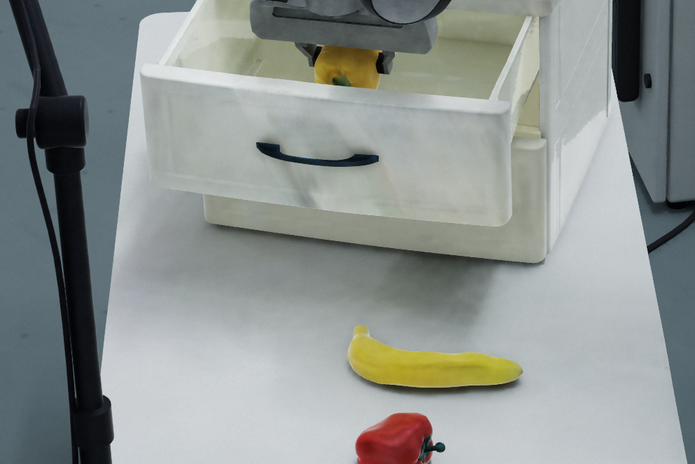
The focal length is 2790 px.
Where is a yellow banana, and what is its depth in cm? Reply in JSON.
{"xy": [399, 363], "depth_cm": 291.7}
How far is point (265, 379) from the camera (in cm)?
296.5
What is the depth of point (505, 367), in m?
2.91
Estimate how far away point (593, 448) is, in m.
2.83
